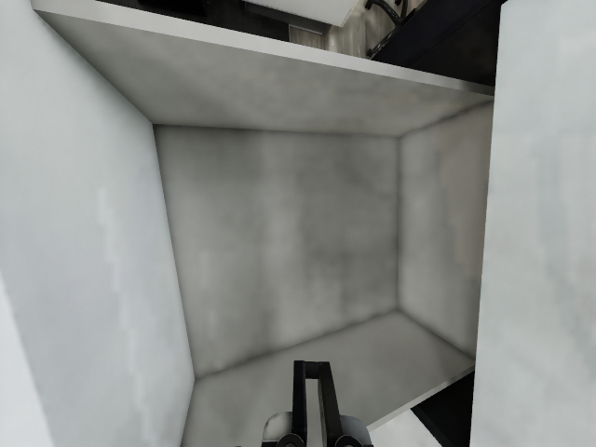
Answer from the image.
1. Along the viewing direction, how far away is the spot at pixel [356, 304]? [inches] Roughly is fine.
11 inches
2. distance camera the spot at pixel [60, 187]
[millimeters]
76 millimeters
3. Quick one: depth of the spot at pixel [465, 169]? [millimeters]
206 millimeters
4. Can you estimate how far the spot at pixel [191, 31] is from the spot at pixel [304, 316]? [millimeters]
289 millimeters
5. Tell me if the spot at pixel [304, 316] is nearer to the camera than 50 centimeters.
yep
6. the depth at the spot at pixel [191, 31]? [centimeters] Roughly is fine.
9 centimeters
